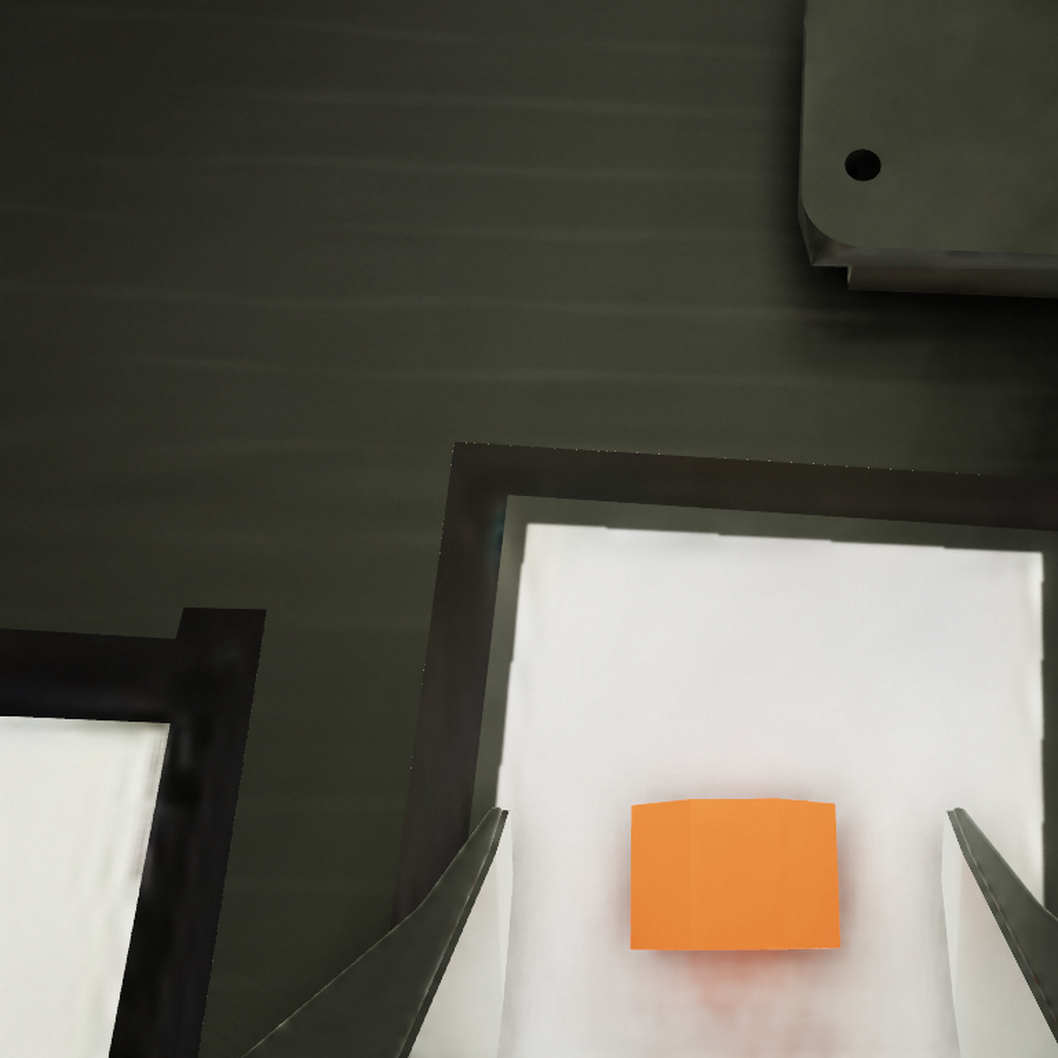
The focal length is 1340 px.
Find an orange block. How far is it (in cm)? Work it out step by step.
Position in the image: (686, 872)
Endpoints: (631, 875), (837, 872)
Size in the image = sqrt((837 - 631)**2 + (875 - 872)**2) = 206 px
Actual size ~ 2.9 cm
Depth = focal length * actual size / size in the image = 1340 * 2.9 / 206 = 18.9 cm
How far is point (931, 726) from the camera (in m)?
0.22
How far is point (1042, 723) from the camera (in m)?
0.22
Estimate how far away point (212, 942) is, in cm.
20.7
